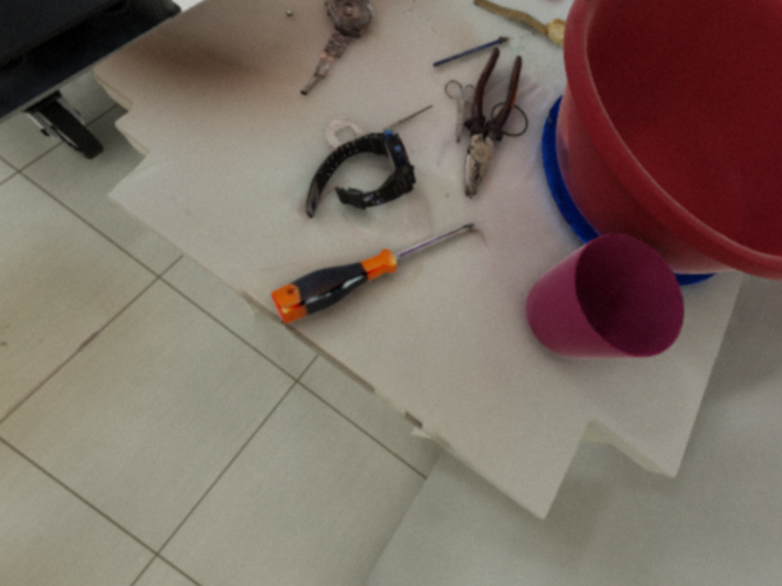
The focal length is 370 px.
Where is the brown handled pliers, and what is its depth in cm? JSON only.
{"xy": [494, 130], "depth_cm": 40.7}
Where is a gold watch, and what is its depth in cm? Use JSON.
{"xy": [558, 24], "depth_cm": 49.5}
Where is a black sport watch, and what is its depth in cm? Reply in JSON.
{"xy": [393, 150], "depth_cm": 33.1}
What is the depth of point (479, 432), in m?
0.33
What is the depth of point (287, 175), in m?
0.35
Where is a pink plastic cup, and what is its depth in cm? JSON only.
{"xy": [607, 299], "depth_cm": 37.4}
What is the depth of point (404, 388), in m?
0.33
